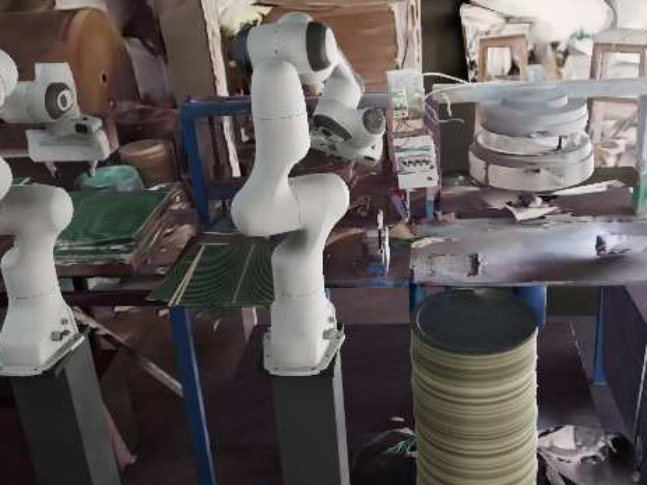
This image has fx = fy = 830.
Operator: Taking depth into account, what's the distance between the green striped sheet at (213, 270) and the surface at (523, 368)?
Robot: 94 cm
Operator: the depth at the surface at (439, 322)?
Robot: 191 cm
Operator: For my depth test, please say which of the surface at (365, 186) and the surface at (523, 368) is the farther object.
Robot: the surface at (365, 186)
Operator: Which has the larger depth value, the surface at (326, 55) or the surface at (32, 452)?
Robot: the surface at (32, 452)
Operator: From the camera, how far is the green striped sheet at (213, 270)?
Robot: 234 cm
